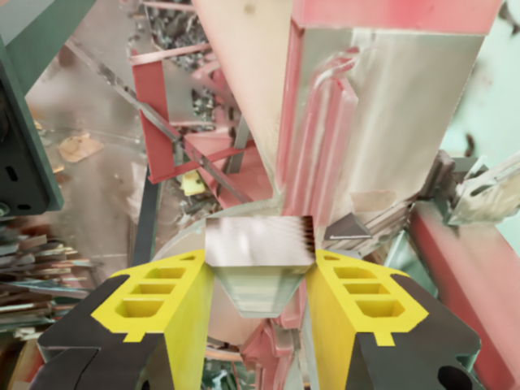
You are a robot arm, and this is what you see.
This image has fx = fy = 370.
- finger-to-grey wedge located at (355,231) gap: 0.271 m
